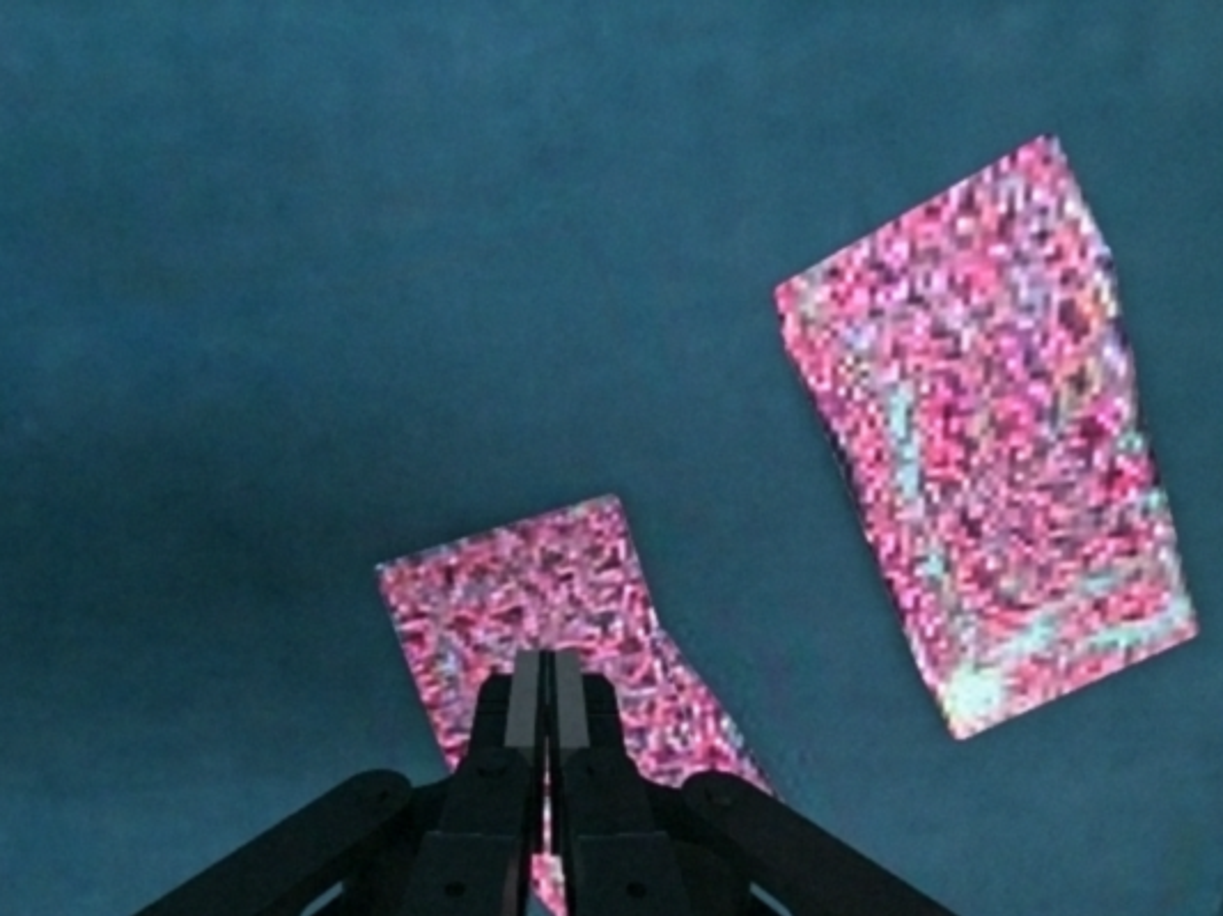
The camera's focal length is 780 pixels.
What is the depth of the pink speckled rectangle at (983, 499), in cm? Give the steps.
Real size ~ 9.4 cm
Edge pixels: (869, 544), (1149, 436)
Size in pixels = sqrt((1149 - 869)**2 + (544 - 436)**2) = 300 px
Distance from the camera = focal length * real size / size in pixels = 780 * 9.4 / 300 = 24.4 cm
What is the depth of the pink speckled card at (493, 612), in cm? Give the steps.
Real size ~ 8.6 cm
Edge pixels: (399, 641), (639, 568)
Size in pixels = sqrt((639 - 399)**2 + (641 - 568)**2) = 251 px
Distance from the camera = focal length * real size / size in pixels = 780 * 8.6 / 251 = 26.7 cm
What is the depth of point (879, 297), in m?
0.240
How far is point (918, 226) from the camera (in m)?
0.236
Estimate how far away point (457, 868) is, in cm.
9.9
